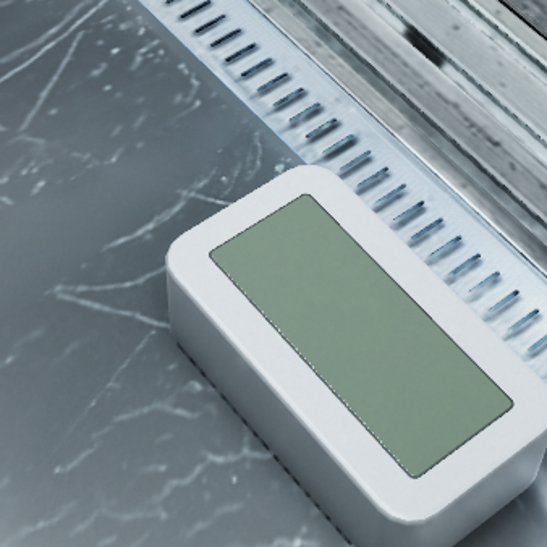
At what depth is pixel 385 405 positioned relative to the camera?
48.6cm

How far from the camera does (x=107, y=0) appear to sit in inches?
25.59

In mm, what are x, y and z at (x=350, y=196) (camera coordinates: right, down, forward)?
(28, -28, 534)

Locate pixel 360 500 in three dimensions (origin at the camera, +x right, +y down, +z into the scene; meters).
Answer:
(0.028, 0.073, 0.477)

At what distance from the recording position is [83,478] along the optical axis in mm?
521

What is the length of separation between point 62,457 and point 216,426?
0.180 feet

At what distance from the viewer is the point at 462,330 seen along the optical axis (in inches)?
19.80

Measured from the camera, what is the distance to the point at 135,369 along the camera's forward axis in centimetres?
54.6

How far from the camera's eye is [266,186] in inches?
21.10

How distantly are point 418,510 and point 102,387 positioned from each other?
0.14 meters

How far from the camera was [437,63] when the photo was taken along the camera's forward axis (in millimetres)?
651

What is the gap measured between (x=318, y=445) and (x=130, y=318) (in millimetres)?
109

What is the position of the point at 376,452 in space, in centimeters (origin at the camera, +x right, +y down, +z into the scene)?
(3.3, 5.7, 47.7)

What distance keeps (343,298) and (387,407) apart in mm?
44

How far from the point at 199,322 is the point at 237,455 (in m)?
0.05

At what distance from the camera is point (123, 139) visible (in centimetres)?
60.6

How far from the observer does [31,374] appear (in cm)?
54.4
